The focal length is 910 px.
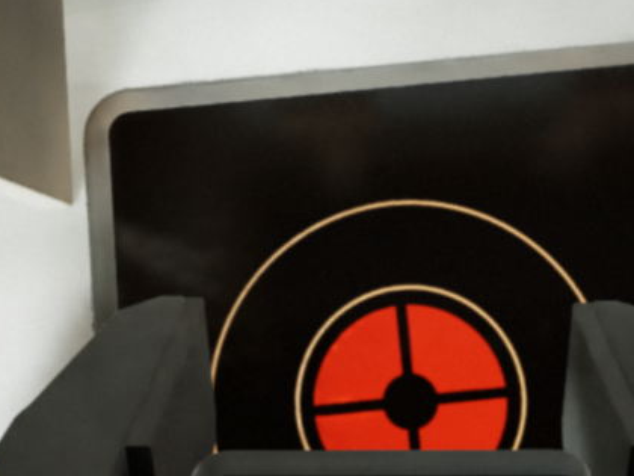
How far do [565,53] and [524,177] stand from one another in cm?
3.7

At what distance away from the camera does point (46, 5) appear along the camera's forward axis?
25.1cm

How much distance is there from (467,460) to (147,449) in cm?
4.7

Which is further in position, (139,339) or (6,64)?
(6,64)

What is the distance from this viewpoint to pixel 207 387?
0.421 ft

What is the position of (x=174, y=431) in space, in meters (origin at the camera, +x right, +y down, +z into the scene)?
(-0.017, 0.023, 0.108)

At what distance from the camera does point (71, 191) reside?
0.26 metres

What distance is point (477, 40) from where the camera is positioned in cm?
25.4

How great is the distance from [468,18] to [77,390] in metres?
0.18

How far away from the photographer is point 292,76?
0.834 ft

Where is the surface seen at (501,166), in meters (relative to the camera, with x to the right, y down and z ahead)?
(0.051, -0.019, 0.246)

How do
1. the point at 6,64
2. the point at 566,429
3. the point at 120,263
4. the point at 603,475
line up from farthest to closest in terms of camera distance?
the point at 120,263, the point at 6,64, the point at 566,429, the point at 603,475

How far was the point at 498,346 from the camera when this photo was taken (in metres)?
0.24

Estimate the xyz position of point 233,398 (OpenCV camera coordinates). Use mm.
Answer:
(-22, 42, 245)

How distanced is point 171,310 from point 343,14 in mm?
155

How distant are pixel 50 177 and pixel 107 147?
20 mm

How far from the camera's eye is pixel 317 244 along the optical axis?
0.25 m

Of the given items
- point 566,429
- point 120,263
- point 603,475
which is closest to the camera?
point 603,475

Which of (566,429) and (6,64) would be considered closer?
(566,429)

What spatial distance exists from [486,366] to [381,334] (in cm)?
2.9

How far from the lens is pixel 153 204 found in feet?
0.83

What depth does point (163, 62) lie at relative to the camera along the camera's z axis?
0.26 meters

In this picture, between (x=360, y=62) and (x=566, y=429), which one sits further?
(x=360, y=62)
